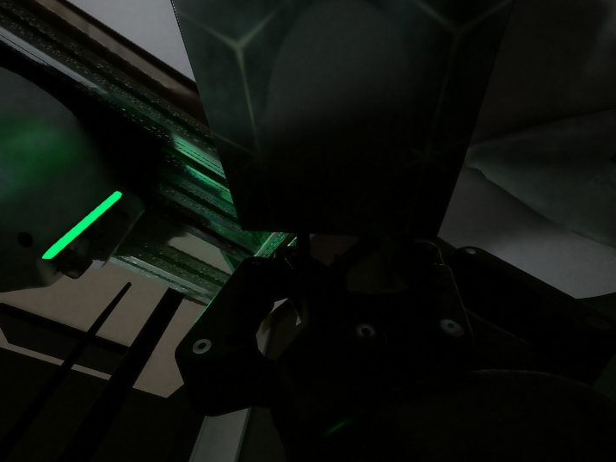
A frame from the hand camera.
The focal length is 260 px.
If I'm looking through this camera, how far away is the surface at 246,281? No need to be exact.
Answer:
about 10 cm
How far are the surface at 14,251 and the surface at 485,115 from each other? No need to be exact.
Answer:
about 36 cm
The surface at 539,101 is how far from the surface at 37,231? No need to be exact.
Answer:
about 38 cm
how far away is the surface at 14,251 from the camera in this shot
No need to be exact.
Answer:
about 17 cm
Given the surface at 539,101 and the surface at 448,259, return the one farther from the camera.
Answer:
the surface at 539,101
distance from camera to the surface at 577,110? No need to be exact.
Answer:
about 20 cm
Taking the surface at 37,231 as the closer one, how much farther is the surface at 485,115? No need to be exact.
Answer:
about 3 cm
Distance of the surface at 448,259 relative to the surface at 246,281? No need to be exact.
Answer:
about 10 cm
